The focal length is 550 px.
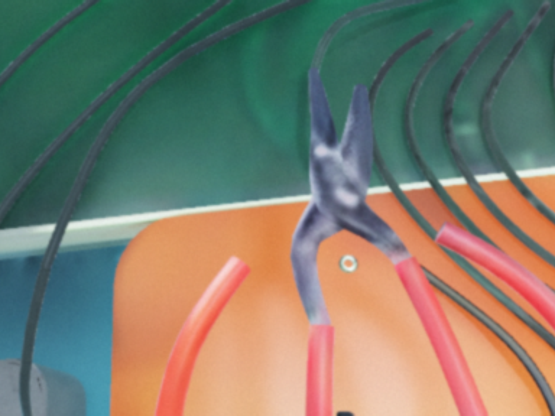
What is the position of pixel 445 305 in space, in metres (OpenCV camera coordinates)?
(0.063, 0.036, 0.205)

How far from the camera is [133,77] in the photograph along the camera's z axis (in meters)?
0.234

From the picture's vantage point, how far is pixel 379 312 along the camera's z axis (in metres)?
0.203

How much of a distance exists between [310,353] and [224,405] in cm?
8.3

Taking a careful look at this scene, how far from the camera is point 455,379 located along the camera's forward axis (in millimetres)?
115

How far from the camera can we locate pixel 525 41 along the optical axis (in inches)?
9.81

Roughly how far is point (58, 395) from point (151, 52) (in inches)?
25.69

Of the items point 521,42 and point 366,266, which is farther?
point 521,42

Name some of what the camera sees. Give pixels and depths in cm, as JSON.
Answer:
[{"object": "red handled scissors", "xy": [338, 197], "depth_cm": 13.2}]

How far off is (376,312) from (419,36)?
0.127 metres

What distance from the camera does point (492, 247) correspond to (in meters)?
0.128

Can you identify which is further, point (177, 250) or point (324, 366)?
point (177, 250)

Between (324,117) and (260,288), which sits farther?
(260,288)

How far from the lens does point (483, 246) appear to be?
12.7cm

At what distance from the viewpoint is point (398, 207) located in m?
0.219

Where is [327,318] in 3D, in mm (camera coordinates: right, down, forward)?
(11, 24, 121)

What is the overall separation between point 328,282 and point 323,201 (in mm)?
81

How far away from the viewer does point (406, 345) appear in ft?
0.652
